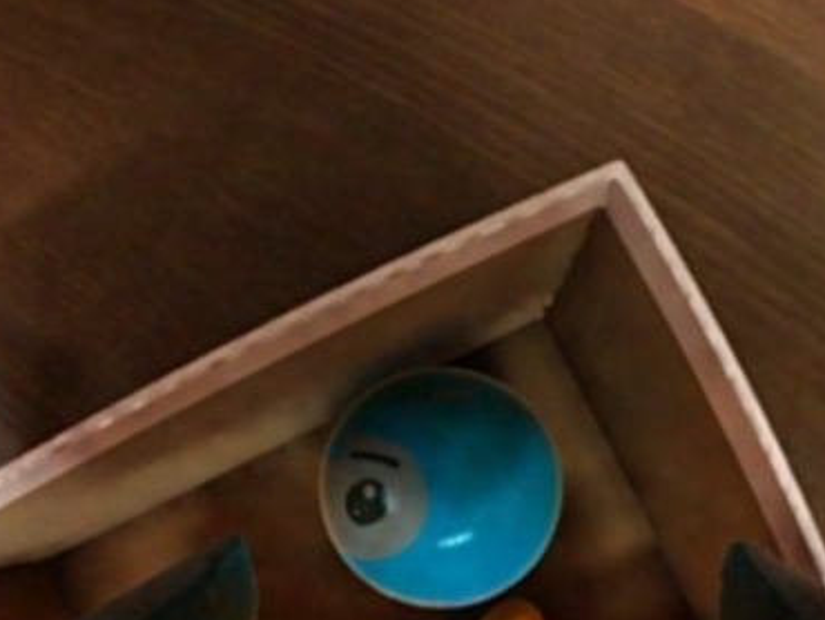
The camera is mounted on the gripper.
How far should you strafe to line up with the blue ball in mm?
left: 8
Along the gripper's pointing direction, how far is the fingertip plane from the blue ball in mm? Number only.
38
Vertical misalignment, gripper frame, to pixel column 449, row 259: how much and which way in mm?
up: 42
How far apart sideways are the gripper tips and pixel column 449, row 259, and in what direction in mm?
left: 6
